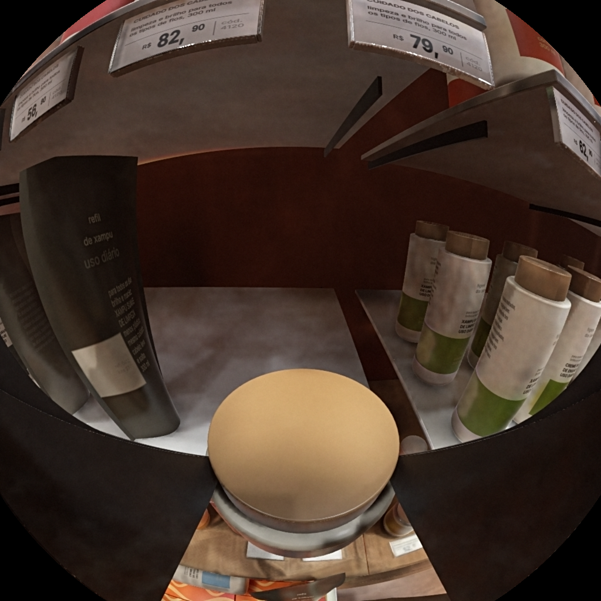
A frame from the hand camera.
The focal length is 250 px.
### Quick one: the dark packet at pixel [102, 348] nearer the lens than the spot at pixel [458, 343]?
Yes.

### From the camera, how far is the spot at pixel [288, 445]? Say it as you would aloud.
Eight centimetres.

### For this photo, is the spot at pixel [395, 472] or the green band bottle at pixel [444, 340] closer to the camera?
The spot at pixel [395, 472].

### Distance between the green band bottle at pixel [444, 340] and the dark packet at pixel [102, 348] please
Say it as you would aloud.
Twenty-nine centimetres.

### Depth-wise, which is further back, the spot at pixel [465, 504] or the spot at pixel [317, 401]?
The spot at pixel [317, 401].

